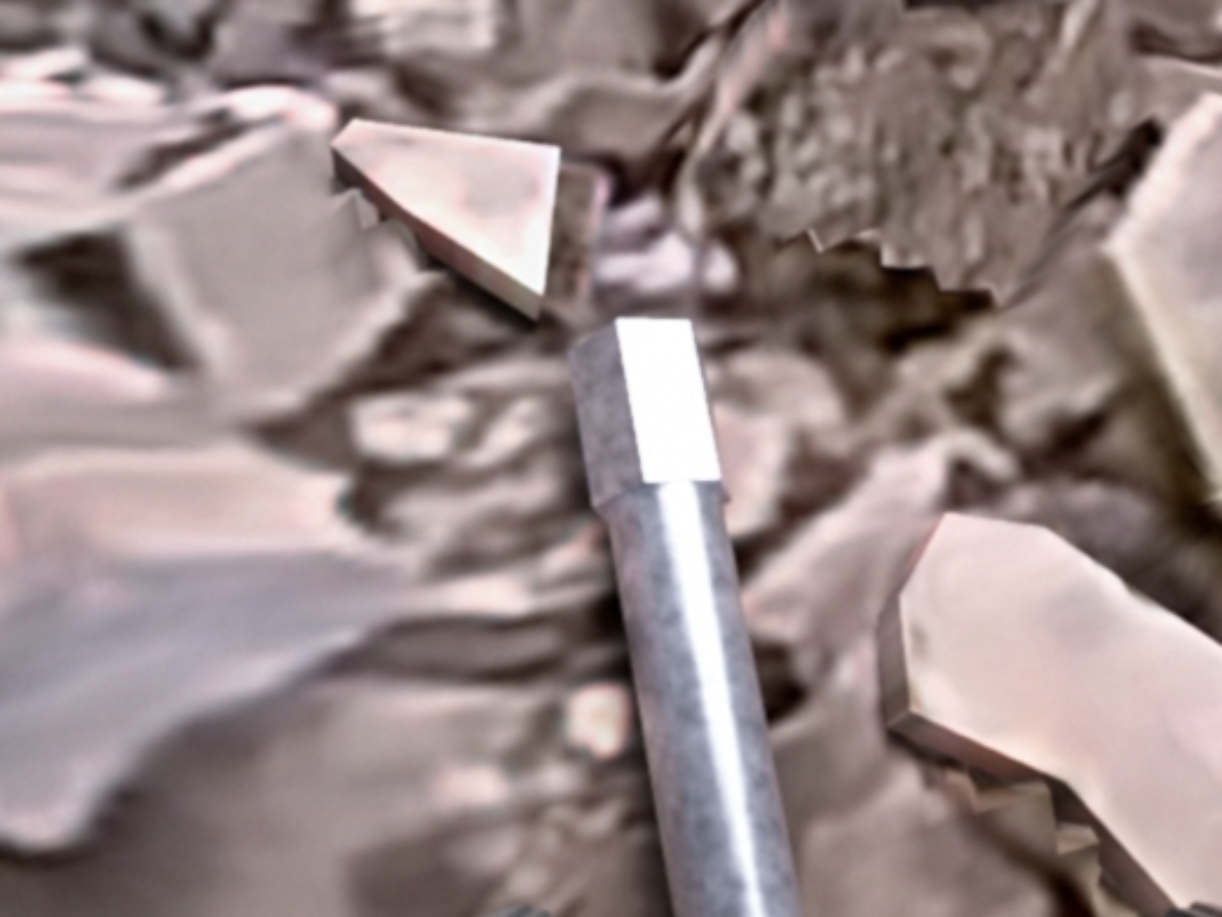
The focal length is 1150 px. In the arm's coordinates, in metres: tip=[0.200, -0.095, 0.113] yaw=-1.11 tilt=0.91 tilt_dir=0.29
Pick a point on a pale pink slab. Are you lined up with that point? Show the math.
Pale pink slab: pixel (1145, 702)
Spot straight below the gripper: (750, 913)
Offset right in the picture ≈ 0.054 m
Offset up in the picture ≈ 0.029 m
Picture right, in the arm's axes = (cos(yaw), sin(yaw)) = (cos(-1.11), sin(-1.11)) = (0.445, -0.896)
Picture up, in the arm's axes = (-sin(yaw), cos(yaw)) = (0.896, 0.445)
Move = offset right × picture right + offset up × picture up = 0.054 × (0.445, -0.896) + 0.029 × (0.896, 0.445) = (0.050, -0.035) m
Target = tip + move = (0.200, -0.095) + (0.050, -0.035) = (0.250, -0.130) m
Length of the move = √(0.050² + (-0.035)²) = 0.061 m
Lined up (within 0.02 m)? 0.061 ≥ 0.02, so no
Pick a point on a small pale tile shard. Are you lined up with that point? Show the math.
Small pale tile shard: pixel (477, 228)
Spot straight below the gripper: (750, 913)
Offset right in the picture ≈ -0.037 m
Offset up in the picture ≈ 0.089 m
Picture right, in the arm's axes = (cos(yaw), sin(yaw)) = (cos(-1.11), sin(-1.11)) = (0.445, -0.896)
Picture up, in the arm's axes = (-sin(yaw), cos(yaw)) = (0.896, 0.445)
Move = offset right × picture right + offset up × picture up = -0.037 × (0.445, -0.896) + 0.089 × (0.896, 0.445) = (0.063, 0.073) m
Target = tip + move = (0.200, -0.095) + (0.063, 0.073) = (0.263, -0.022) m
Length of the move = √(0.063² + 0.073²) = 0.096 m
Lined up (within 0.02 m)? 0.096 ≥ 0.02, so no
